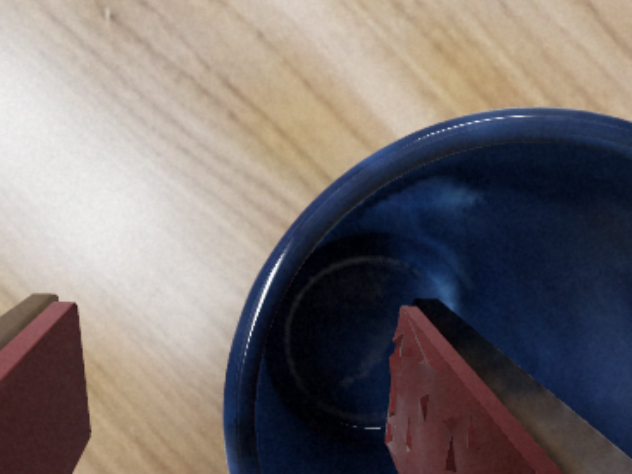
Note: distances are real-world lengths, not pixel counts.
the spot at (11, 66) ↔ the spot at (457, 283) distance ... 0.15 meters.
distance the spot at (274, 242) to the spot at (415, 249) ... 0.04 meters.
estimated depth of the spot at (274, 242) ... 0.18 meters.
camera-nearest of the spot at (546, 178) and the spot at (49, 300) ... The spot at (49, 300).
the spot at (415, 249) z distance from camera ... 0.17 meters.
